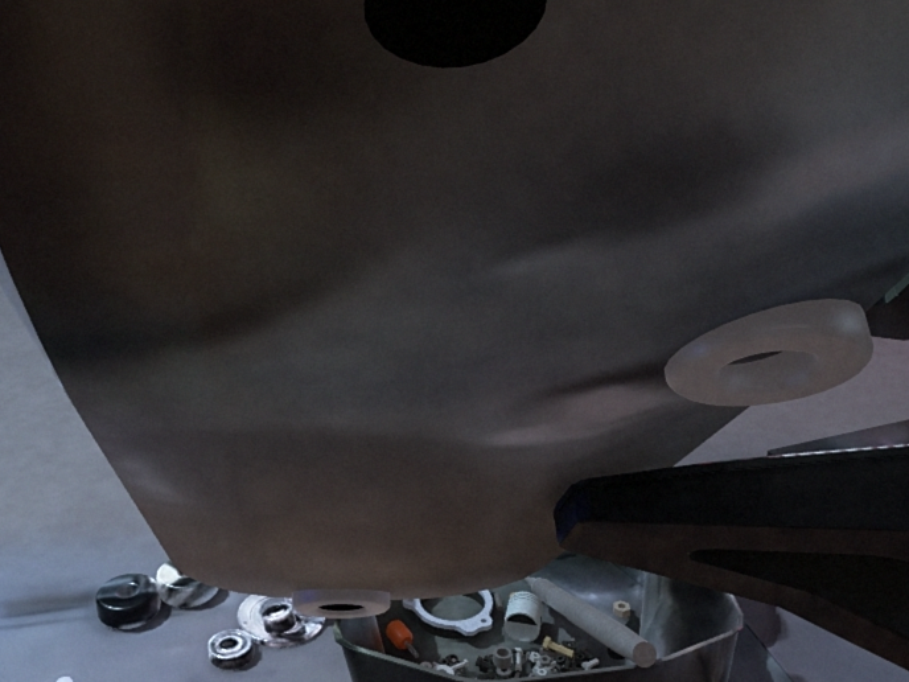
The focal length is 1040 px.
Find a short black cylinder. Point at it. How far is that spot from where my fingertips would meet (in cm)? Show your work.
Where the fingertips would meet: pixel (349, 383), depth ≈ 8.2 cm
Short black cylinder: pixel (123, 602), depth ≈ 130.1 cm
Forward = object depth − fingertip depth = 130.1 − 8.2 = 121.9 cm
Right of the fingertips ≈ -26.6 cm
Down from the fingertips ≈ 41.8 cm
Distance = √(forward² + right² + down²) = √(121.9² + (-26.6)² + 41.8²) = 131.6 cm
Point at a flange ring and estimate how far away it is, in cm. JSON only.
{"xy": [415, 604], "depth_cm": 128.3}
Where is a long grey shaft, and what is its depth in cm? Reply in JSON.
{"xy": [581, 616], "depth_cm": 109.2}
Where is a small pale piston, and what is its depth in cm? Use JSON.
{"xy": [529, 628], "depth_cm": 126.2}
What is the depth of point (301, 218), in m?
0.069
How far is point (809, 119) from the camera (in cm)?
6.0
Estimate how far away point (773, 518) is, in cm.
11.2
